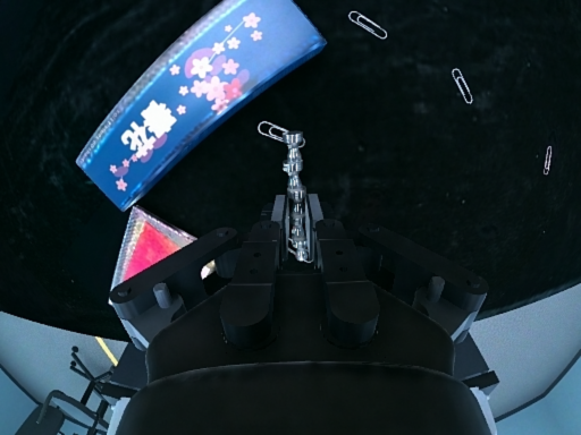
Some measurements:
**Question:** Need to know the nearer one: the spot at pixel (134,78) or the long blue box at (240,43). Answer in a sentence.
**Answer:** I'd say the long blue box at (240,43).

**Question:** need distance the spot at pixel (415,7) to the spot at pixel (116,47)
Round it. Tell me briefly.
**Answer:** Around 8 inches, point to point.

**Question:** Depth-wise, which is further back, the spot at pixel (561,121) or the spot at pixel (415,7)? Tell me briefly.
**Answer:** the spot at pixel (561,121)

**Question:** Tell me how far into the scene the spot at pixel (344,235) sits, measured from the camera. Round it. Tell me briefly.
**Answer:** Roughly 4 inches.

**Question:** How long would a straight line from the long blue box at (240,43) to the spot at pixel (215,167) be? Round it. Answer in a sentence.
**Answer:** That's roughly 3 inches.

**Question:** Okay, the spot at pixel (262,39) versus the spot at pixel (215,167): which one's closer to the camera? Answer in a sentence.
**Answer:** The spot at pixel (262,39) is closer to the camera.

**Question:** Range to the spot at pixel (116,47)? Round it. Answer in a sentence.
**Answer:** It's 5 inches away.

